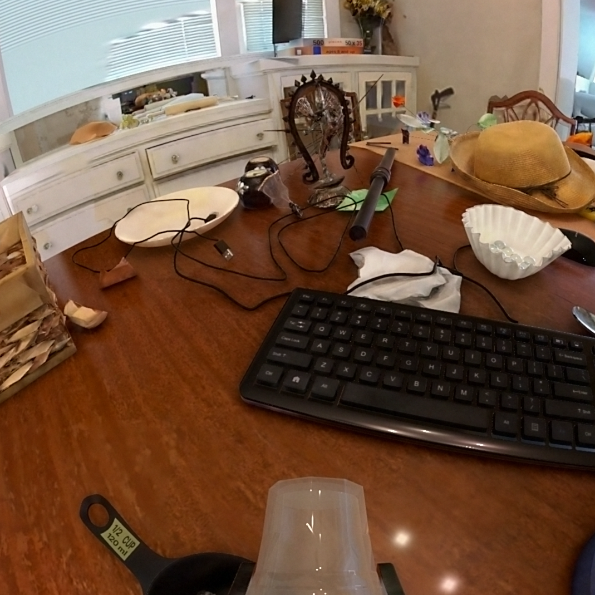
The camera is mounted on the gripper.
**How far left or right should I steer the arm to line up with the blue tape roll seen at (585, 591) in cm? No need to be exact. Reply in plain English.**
Something like 16 cm to the right.

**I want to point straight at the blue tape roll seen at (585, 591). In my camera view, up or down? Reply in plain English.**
Needs to go down.

